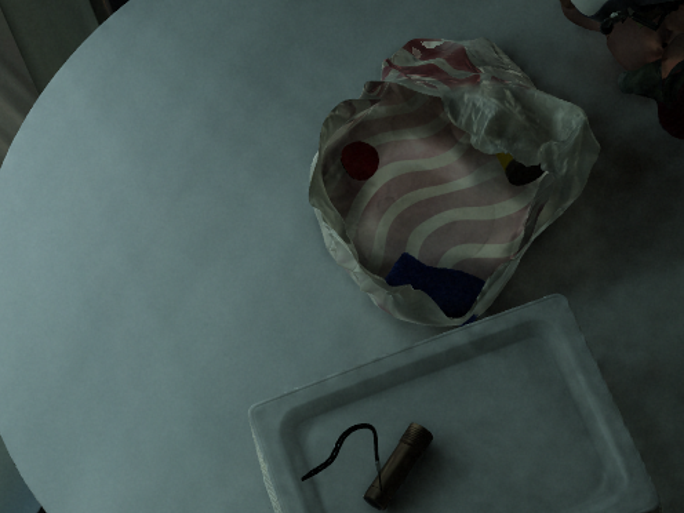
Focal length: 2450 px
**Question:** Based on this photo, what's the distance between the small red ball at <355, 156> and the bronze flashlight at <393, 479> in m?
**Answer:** 0.49 m

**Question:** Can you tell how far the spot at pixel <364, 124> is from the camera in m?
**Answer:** 2.86 m

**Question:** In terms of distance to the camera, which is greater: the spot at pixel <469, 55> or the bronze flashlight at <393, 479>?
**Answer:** the spot at pixel <469, 55>

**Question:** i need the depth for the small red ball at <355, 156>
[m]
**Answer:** 2.79 m

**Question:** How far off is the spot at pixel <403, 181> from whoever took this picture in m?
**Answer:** 2.82 m

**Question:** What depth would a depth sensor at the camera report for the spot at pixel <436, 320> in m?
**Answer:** 2.68 m

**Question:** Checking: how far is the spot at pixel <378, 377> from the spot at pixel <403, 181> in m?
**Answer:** 0.37 m

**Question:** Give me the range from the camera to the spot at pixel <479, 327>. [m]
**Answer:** 2.53 m

